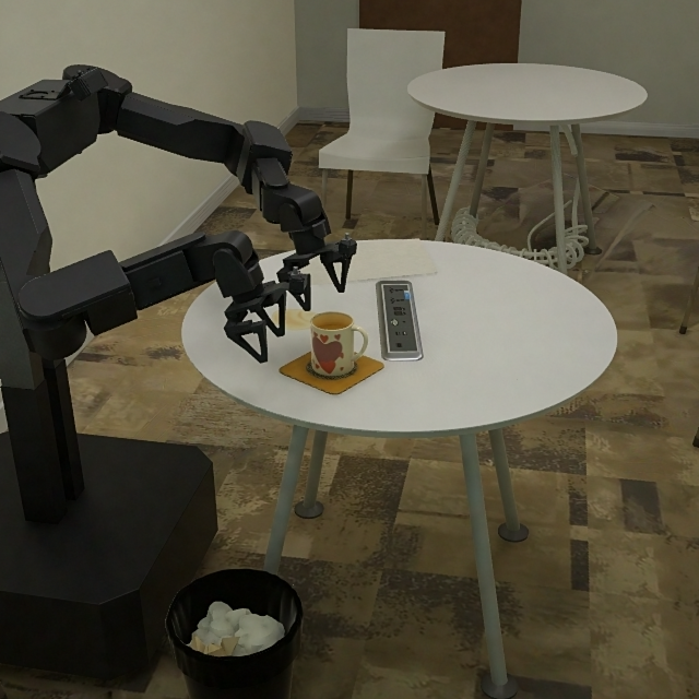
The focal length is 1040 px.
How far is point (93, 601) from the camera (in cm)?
212.7
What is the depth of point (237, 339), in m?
1.701
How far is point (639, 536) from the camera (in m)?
2.687
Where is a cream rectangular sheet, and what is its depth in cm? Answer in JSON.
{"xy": [403, 248], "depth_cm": 252.1}
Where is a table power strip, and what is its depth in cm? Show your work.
Pixel: (406, 332)
Edge pixels: (379, 322), (416, 319)
Apparent size = √((416 - 379)² + (322 - 319)²) = 37 px
Real size ≈ 8.0 cm
Depth = focal length × real size / apparent size = 1040 × 8.0 / 37 = 224.9 cm
